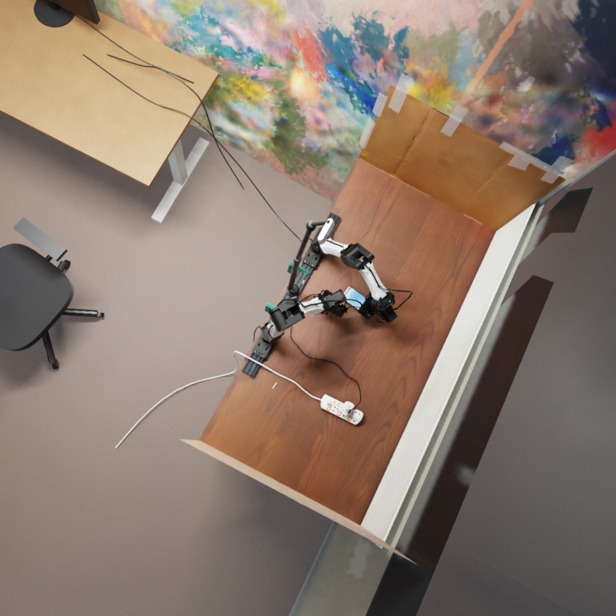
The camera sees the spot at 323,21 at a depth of 2.2 m.
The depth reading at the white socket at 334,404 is 2.6 m.
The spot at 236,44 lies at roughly 2.7 m from the camera.
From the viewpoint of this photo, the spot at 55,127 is 2.8 m away.
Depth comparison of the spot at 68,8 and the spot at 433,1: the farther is the spot at 68,8.
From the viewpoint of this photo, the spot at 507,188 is 2.6 m away.
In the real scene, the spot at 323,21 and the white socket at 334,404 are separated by 1.6 m, point to point.
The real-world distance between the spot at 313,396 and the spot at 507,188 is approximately 1.3 m.
